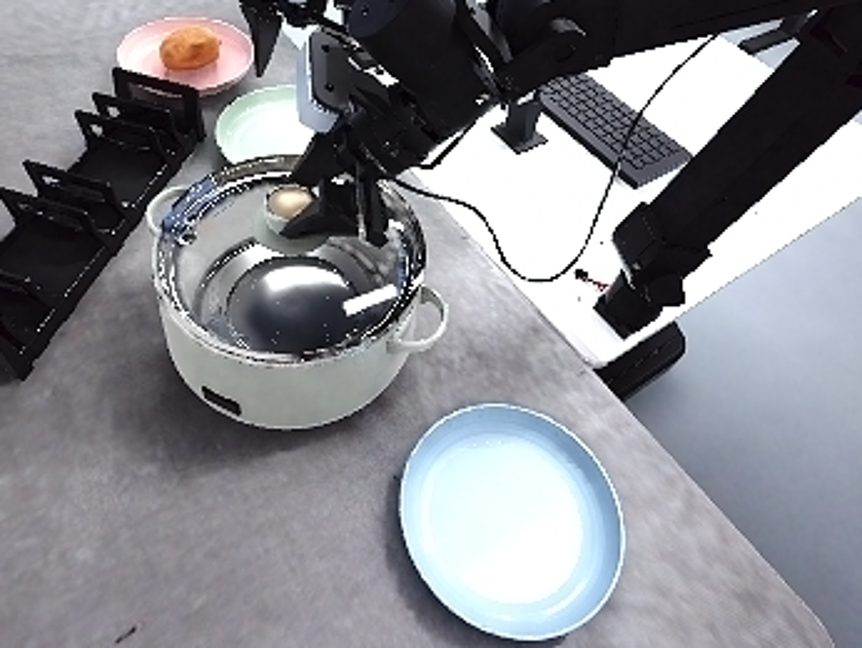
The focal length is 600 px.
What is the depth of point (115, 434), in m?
0.558
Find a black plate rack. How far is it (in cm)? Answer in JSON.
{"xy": [71, 247], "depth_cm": 67.8}
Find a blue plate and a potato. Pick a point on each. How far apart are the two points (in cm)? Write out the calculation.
Blue plate: pixel (551, 534), depth ~ 54.0 cm
Potato: pixel (198, 48), depth ~ 88.1 cm
Gap in the image plane ~ 70.4 cm
Depth gap = 88.1 - 54.0 = 34.1 cm
Distance = sqrt(gap in the image plane**2 + depth gap**2) = sqrt(70.4**2 + 34.1**2) = 78.2 cm
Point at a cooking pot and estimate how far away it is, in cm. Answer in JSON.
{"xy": [362, 382], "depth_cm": 53.2}
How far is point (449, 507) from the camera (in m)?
0.545
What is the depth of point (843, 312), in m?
1.772
